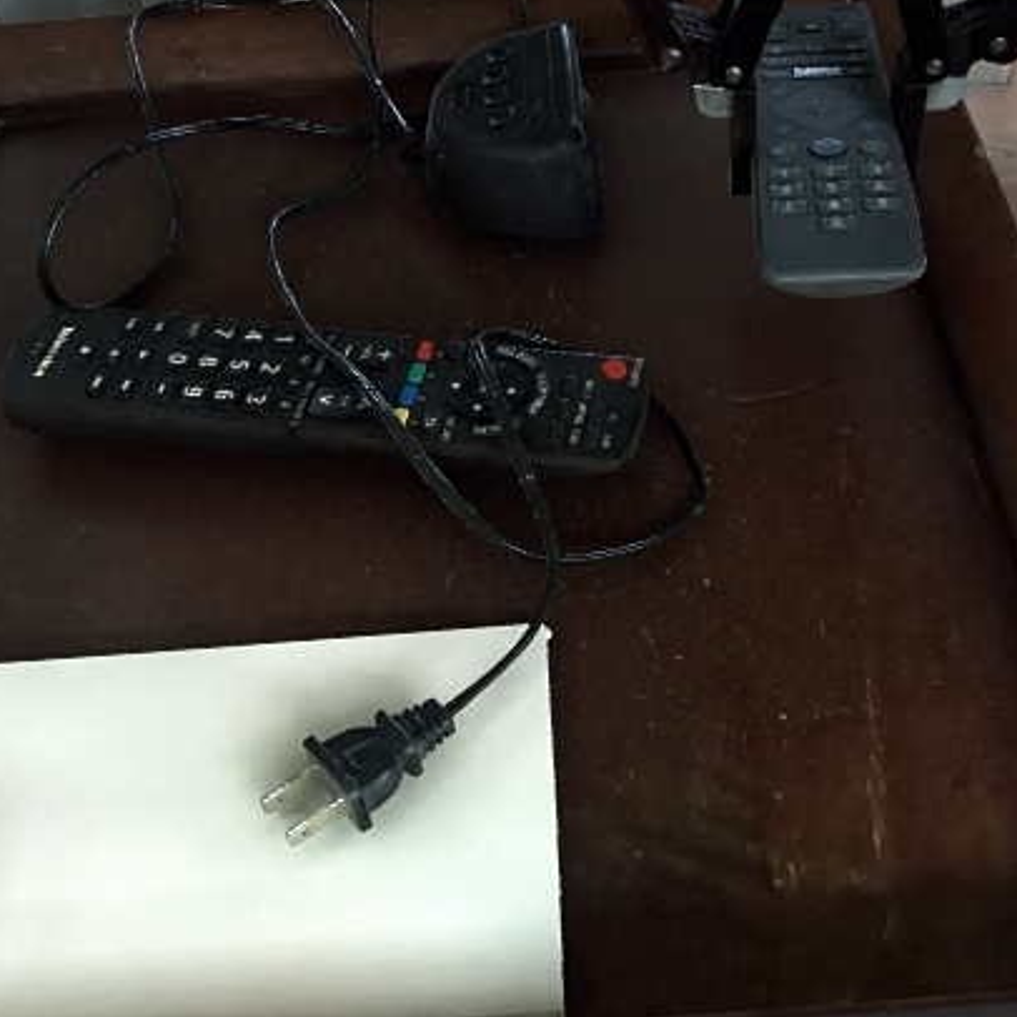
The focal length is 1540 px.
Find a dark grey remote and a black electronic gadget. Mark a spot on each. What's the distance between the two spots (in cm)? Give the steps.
Dark grey remote: pixel (815, 131), depth ≈ 47.3 cm
Black electronic gadget: pixel (512, 129), depth ≈ 56.0 cm
Difference in the image plane ≈ 10.1 cm
Depth difference = 56.0 - 47.3 = 8.7 cm
Total distance = √(difference in the image plane² + depth difference²) = √(10.1² + 8.7²) = 13.3 cm
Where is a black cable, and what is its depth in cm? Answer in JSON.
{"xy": [402, 745], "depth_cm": 39.3}
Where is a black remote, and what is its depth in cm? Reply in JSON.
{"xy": [269, 392], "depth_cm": 48.7}
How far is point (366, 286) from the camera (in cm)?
56.6
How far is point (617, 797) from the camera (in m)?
0.408
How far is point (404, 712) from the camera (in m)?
0.403
